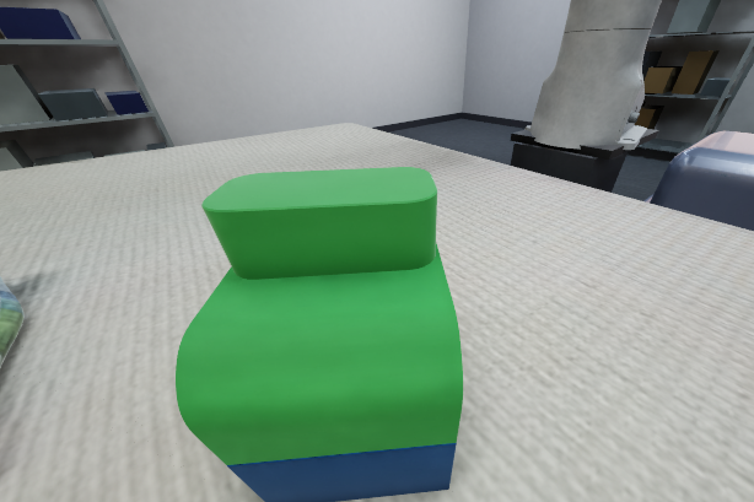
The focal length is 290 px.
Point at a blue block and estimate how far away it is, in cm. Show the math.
Position in the image: (297, 480)
Edges: (248, 487), (452, 466)
Size in pixels = sqrt((452 - 248)^2 + (487 - 466)^2) = 205 px
Actual size: about 6.3 cm
Depth = focal length * actual size / size in pixels = 290 * 6.3 / 205 = 8.9 cm
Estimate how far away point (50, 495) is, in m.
0.10
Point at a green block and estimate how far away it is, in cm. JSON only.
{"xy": [310, 349], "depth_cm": 6.5}
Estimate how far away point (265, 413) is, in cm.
6.5
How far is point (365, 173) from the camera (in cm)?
8.8
